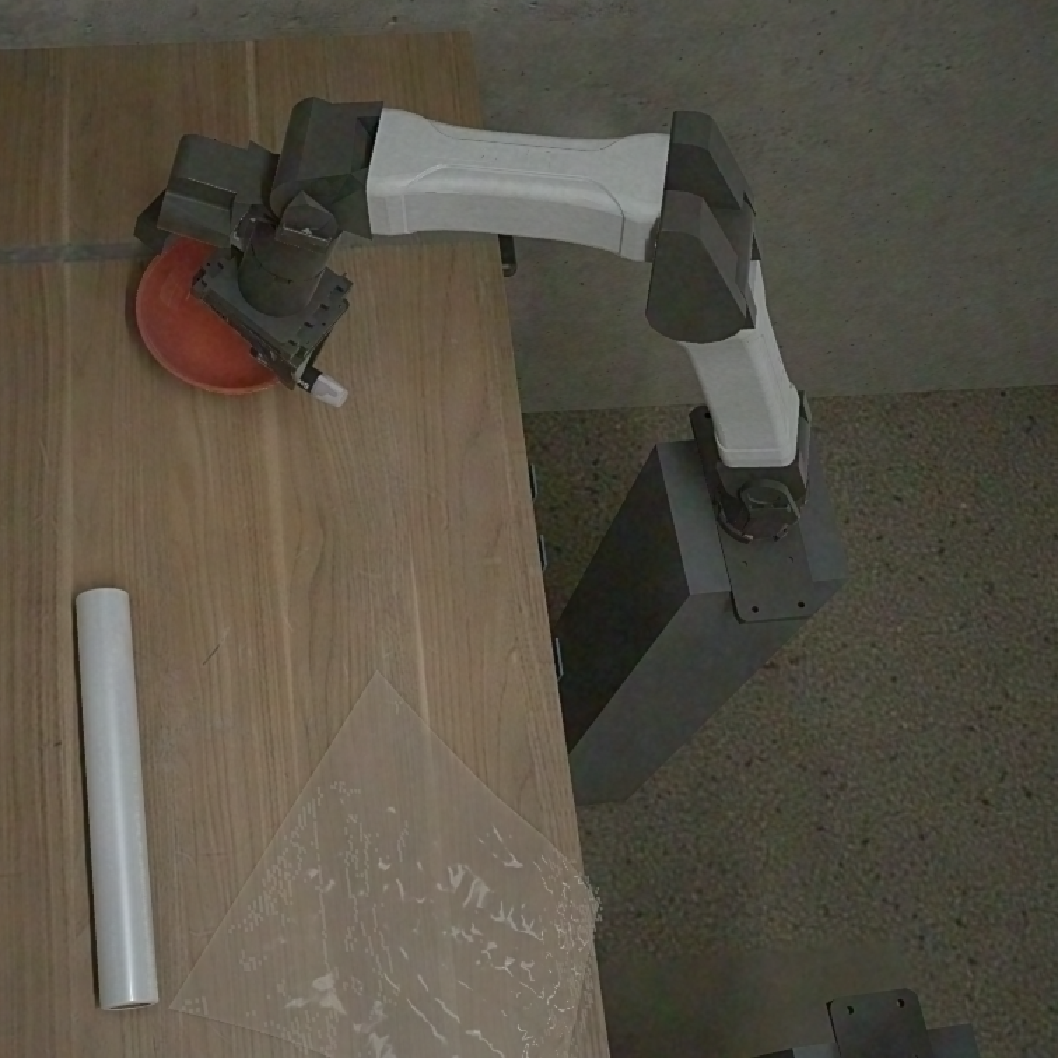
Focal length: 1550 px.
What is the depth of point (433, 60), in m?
1.479
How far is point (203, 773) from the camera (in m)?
1.199
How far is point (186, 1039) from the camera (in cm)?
112.3
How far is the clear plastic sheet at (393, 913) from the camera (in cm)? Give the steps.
True size: about 26.1 cm
Edge pixels: (272, 839), (573, 1024)
Size in the image = sqrt((573 - 272)^2 + (1024 - 839)^2) = 353 px
Depth = focal length * true size / size in the image = 1550 * 26.1 / 353 = 114.6 cm
